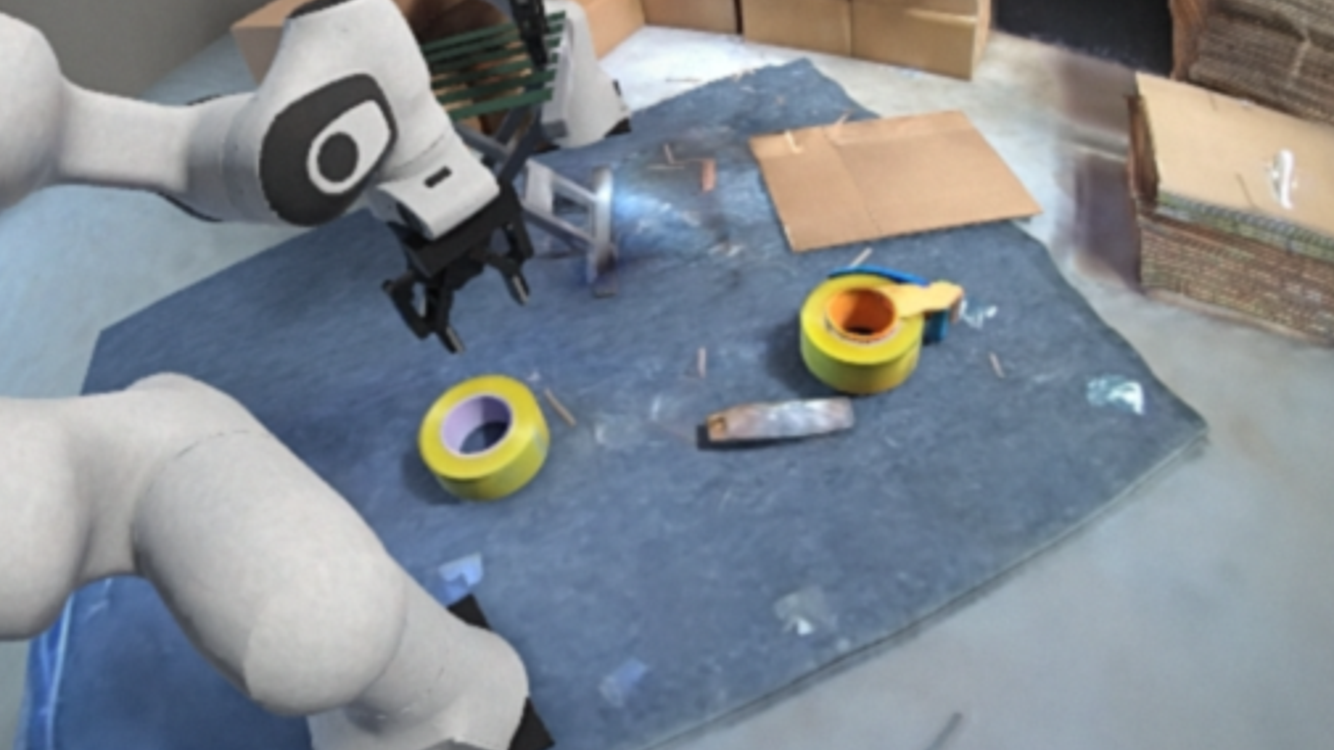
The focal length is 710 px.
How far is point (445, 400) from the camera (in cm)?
77.4
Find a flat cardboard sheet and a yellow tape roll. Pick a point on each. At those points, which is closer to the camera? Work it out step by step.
Flat cardboard sheet: at (915, 162), depth ~ 96.8 cm
Yellow tape roll: at (450, 429), depth ~ 76.2 cm
Comparison: 76.2 < 96.8
Closer to the camera: yellow tape roll
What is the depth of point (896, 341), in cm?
70.1
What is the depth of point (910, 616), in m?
0.573
